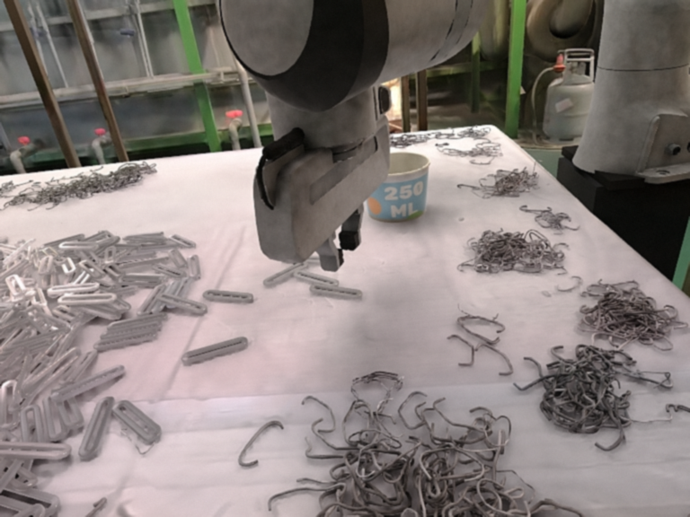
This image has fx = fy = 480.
> What's the 3D distance the loose link @ (183, 359) to the spot at (393, 385), in inches? Digits only.
7.4
> The spot at (137, 214) is it farther from camera than the loose link @ (183, 359)?
yes
> How far apart, point to point, are the spot at (302, 192) and the spot at (33, 233), in inches? Digits only.
23.3
> What's the additional depth of the spot at (33, 233) compared with the spot at (243, 415), in inches? Digits only.
14.7
> If I drew a straight line from the spot at (243, 415) to the spot at (614, 281), how long would it be, in inches? Digits only.
14.5
> In this picture, how far from the camera is the spot at (302, 192), in inches? Digits only.
13.9
> which one closer to camera, the spot at (393, 385) or the spot at (614, 281)?
spot at (393, 385)
> the spot at (689, 286) further than 89 inches from cam
no
